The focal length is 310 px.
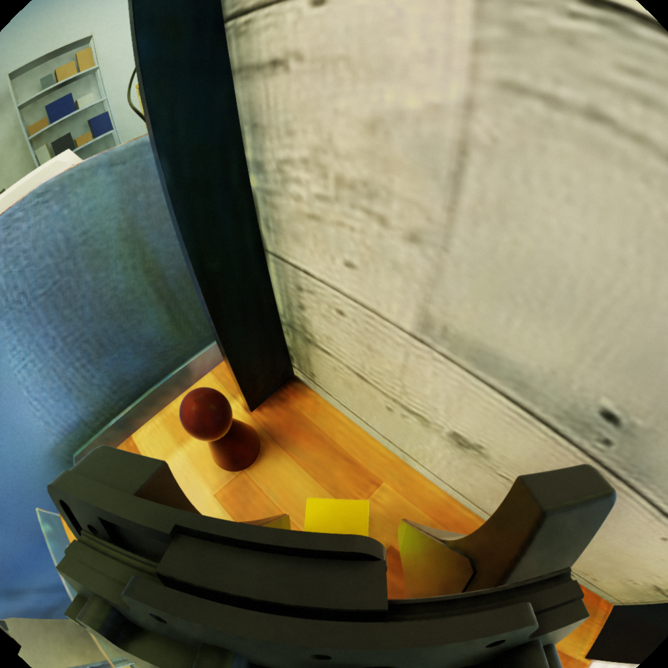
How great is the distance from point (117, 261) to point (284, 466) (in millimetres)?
206

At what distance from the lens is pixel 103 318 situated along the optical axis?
8.40 inches

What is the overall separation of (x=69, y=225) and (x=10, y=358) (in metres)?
0.121

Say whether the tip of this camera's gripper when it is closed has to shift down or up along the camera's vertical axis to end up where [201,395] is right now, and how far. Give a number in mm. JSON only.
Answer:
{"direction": "up", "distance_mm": 64}

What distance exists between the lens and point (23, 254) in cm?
14.2

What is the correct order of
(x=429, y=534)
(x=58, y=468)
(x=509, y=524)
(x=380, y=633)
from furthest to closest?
(x=58, y=468), (x=429, y=534), (x=509, y=524), (x=380, y=633)

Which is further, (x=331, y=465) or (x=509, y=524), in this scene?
(x=331, y=465)

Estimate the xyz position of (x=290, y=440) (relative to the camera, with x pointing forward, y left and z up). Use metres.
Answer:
(0.209, 0.031, -0.075)

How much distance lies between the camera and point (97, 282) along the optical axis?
0.198 meters

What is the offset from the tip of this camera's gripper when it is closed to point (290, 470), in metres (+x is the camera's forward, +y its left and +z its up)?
(0.058, 0.035, 0.004)

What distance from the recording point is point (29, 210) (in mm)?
134

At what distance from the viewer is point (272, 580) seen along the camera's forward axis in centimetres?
2.9

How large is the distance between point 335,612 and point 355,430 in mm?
191

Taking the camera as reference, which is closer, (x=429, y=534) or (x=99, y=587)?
(x=99, y=587)

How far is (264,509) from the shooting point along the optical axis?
0.581ft

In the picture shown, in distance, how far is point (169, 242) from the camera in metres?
0.234

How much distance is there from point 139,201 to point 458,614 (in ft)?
0.924

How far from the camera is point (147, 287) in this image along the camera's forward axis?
23.5 cm

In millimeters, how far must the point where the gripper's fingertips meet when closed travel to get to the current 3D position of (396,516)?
53

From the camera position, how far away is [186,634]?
22mm

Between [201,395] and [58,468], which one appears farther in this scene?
[58,468]

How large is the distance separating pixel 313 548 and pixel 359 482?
0.172 meters

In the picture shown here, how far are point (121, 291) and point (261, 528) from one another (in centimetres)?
25.6

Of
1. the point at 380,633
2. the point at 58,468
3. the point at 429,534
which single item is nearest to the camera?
the point at 380,633

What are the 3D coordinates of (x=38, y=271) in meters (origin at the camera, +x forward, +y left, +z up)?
(0.156, 0.223, 0.048)

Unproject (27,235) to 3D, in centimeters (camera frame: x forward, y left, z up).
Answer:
(13.9, 22.5, 7.2)

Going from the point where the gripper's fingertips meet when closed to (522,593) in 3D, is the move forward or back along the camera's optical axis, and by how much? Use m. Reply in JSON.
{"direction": "back", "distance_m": 0.110}
